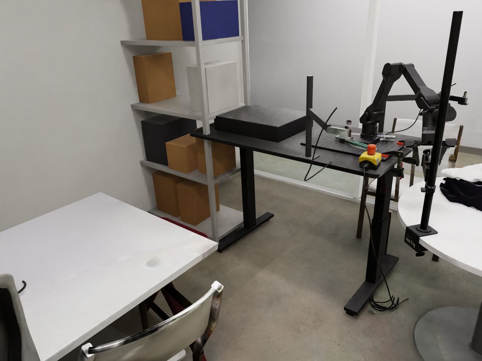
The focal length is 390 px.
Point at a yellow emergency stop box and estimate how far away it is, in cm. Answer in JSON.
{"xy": [363, 159], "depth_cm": 170.2}
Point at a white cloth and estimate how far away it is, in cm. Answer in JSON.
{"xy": [469, 174], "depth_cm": 168.9}
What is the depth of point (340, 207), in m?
3.163
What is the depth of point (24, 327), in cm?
85.7
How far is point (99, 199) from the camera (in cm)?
182.5
